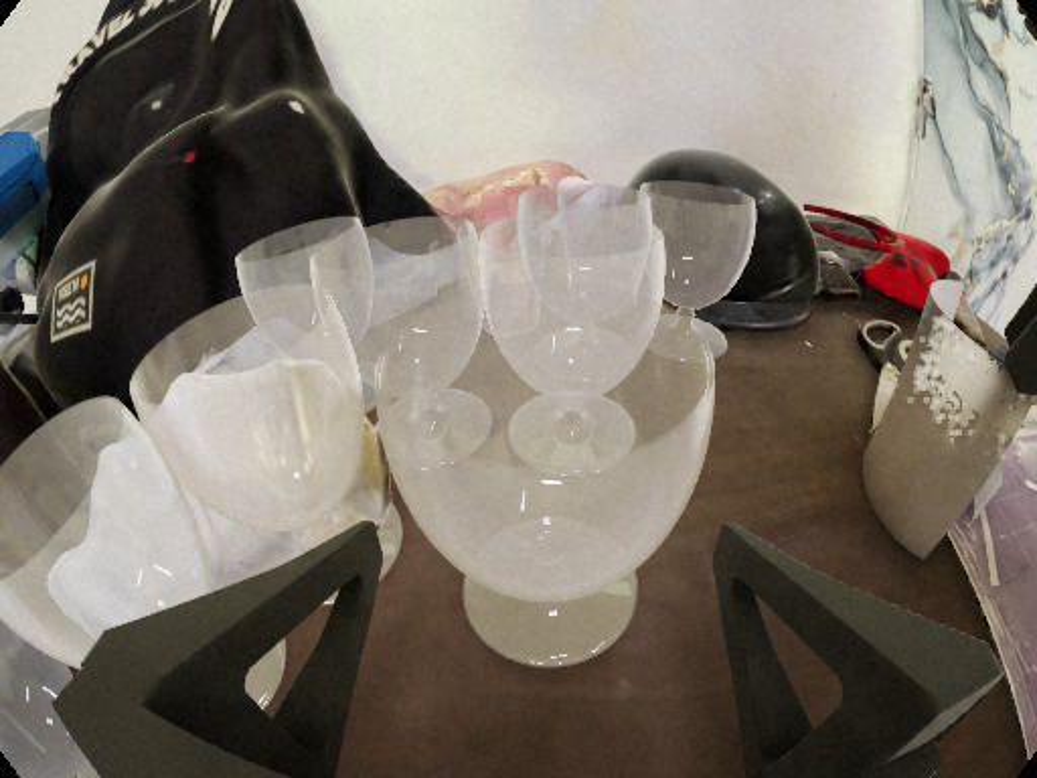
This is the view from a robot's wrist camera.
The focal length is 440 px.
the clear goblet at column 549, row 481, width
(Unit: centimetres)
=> 5.8 centimetres
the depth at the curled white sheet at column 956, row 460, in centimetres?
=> 10.8 centimetres
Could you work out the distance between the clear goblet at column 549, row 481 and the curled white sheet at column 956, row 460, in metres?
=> 0.175 metres
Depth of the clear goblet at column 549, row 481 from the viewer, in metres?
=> 0.064 metres
